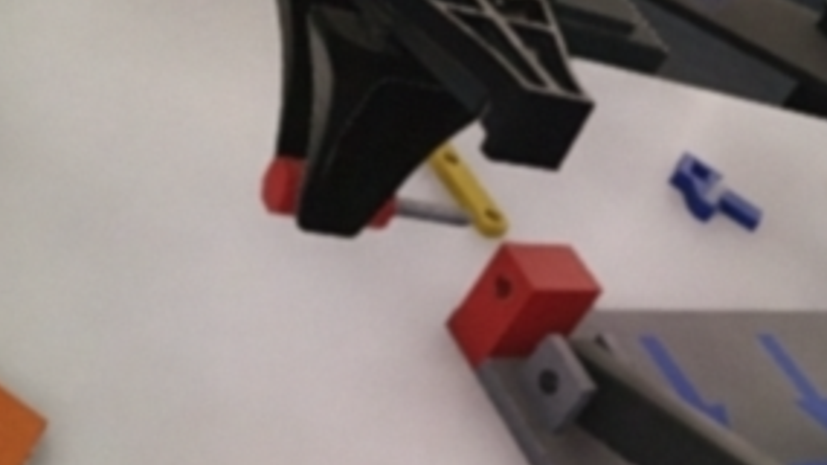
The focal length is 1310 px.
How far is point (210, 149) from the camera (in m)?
0.475
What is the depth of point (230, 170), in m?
0.471
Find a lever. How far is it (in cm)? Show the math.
Location: (689, 172)
Edge pixels: (676, 165), (742, 226)
Apparent size = √((742 − 676)² + (226 − 165)²) = 90 px
Actual size ≈ 4.3 cm
Distance from the camera = focal length × actual size / apparent size = 1310 × 4.3 / 90 = 62.6 cm
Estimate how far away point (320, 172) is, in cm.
35.9
